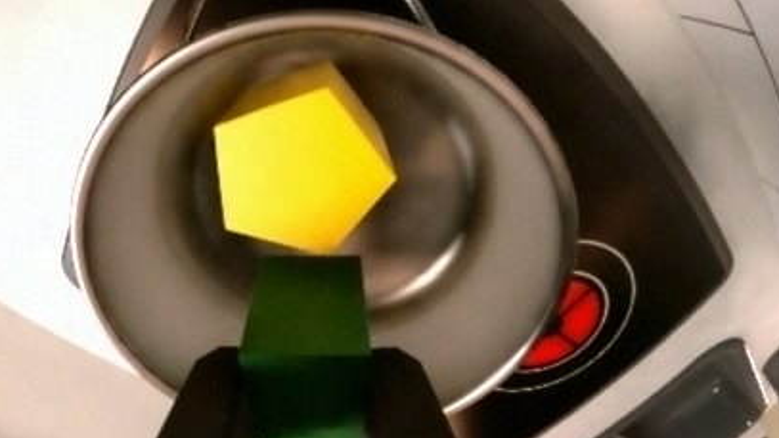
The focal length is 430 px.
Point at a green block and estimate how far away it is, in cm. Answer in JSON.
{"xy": [299, 362], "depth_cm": 8.2}
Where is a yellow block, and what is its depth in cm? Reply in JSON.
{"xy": [332, 159], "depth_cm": 8.6}
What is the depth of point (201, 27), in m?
0.104
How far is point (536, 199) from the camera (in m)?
0.093
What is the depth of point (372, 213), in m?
0.140
